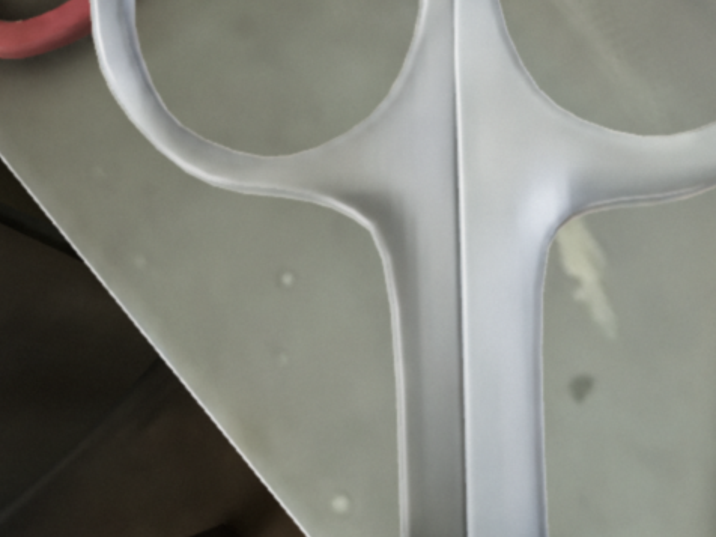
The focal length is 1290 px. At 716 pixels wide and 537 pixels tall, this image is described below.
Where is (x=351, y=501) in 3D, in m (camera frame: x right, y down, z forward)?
(-0.001, 0.036, 0.201)

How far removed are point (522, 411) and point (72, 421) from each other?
4.270 ft

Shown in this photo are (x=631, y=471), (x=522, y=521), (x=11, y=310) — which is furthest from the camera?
(x=11, y=310)

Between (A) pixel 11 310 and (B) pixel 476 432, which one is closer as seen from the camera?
(B) pixel 476 432

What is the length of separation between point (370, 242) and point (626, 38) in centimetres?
5.2

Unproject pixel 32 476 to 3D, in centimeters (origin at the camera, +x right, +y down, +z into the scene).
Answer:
(-35.4, 22.6, 140.7)

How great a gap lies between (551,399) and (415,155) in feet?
0.342

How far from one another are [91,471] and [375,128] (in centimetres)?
154.8

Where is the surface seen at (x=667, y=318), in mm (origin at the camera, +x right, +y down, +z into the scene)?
(48, 8, 199)

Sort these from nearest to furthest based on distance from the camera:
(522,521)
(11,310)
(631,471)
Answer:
1. (522,521)
2. (631,471)
3. (11,310)

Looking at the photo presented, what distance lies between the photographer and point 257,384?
0.671ft

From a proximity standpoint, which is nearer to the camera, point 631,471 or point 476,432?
point 476,432

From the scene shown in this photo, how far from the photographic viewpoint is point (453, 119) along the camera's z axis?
10.3cm

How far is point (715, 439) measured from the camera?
19.6 cm

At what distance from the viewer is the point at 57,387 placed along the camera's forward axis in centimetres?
122.6

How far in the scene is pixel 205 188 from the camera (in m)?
0.209

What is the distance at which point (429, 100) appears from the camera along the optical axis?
10.3cm

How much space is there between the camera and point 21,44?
0.682 feet

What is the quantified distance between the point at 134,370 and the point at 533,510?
132.5 centimetres

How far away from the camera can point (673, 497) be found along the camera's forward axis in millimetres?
196

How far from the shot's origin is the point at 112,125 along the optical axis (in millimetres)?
212

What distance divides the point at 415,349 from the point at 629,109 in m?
0.113

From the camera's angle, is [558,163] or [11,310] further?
[11,310]
